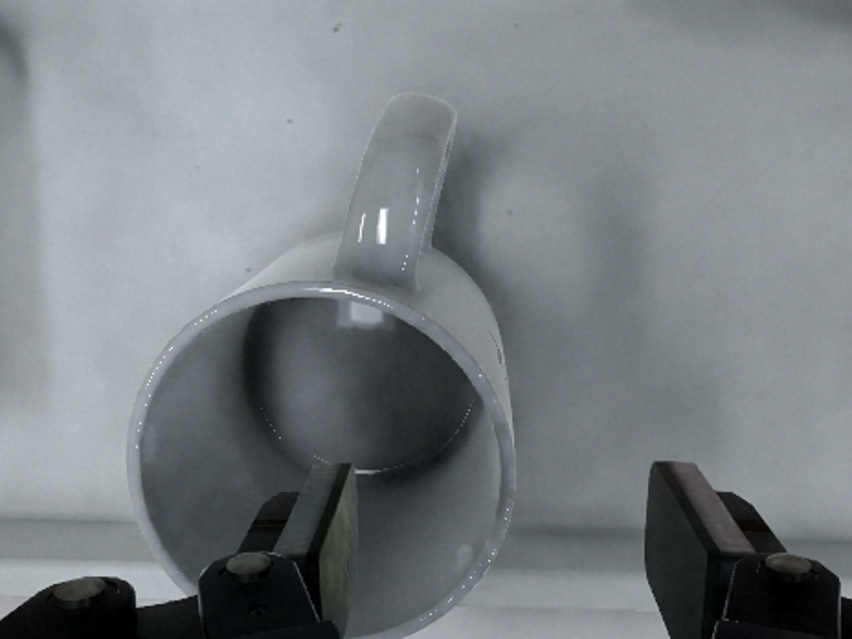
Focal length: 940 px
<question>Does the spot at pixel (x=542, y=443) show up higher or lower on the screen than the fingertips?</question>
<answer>Higher.</answer>
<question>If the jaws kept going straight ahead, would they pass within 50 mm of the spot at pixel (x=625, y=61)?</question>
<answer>No.</answer>
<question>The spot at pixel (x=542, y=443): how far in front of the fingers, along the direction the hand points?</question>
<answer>128 mm.</answer>
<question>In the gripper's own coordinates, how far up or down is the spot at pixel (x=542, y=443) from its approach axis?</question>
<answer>33 mm down.</answer>
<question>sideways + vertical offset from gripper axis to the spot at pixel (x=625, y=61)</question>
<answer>39 mm right, then 80 mm up.</answer>
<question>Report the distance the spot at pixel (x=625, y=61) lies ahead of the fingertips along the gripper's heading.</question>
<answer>130 mm.</answer>
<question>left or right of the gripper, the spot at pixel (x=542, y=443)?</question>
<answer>Right.</answer>
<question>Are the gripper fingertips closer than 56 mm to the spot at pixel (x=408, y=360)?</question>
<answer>No.</answer>
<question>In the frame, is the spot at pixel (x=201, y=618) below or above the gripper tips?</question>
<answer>Below.</answer>
